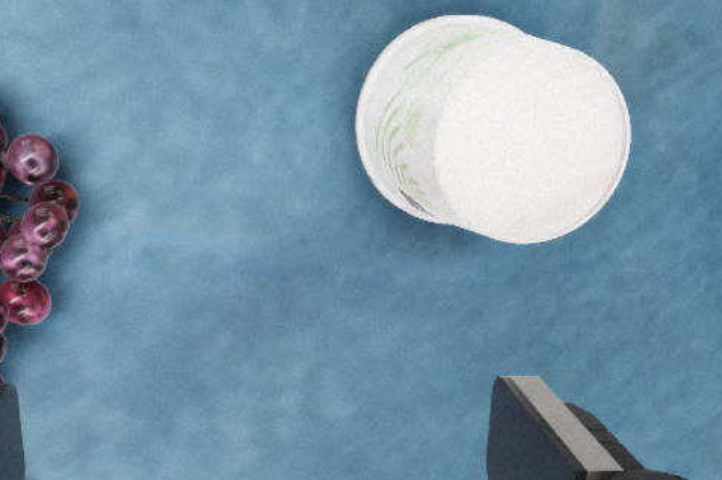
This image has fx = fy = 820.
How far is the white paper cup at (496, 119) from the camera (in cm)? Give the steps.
True size ≈ 5.4 cm
Edges: (461, 227), (525, 34)
Size in pixels = √((525 − 461)² + (227 − 34)²) = 203 px
Distance = focal length × true size / size in pixels = 820 × 5.4 / 203 = 21.8 cm
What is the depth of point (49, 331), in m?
0.330
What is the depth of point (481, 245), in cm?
31.9
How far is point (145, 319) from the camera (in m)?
0.328
